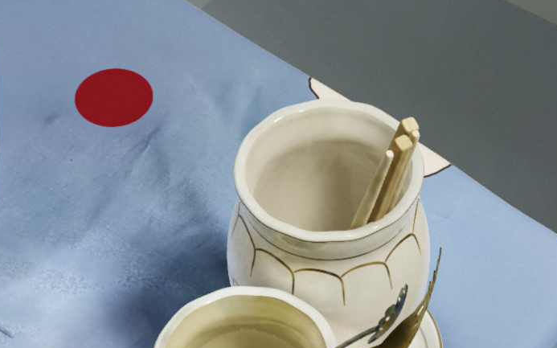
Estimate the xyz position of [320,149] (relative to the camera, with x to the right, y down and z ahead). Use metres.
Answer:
(0.020, -0.012, 1.145)

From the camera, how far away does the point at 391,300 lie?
1.112m

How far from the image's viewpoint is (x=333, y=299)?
1099 mm

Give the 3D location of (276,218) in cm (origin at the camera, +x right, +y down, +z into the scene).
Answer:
(-0.1, 2.2, 117.9)

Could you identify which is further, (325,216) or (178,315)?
(325,216)

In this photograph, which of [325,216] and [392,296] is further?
[325,216]

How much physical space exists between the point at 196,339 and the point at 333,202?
12.0 centimetres

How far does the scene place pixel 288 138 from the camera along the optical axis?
3.703ft

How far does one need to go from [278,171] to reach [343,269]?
0.081 meters

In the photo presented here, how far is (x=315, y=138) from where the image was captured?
113.5cm

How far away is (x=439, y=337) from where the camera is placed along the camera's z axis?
1205 millimetres

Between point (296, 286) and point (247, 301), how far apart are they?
0.023 m

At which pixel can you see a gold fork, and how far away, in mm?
(407,328), 1029 mm

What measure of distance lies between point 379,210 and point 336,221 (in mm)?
129

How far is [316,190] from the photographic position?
1176 millimetres

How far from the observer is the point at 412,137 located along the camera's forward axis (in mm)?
1018

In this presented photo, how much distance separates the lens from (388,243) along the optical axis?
109.2cm

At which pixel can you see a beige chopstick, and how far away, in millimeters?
[357,223], 1072 millimeters

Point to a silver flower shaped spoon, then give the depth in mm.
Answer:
(381,330), 1027 mm

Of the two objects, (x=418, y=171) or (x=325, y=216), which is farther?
(x=325, y=216)
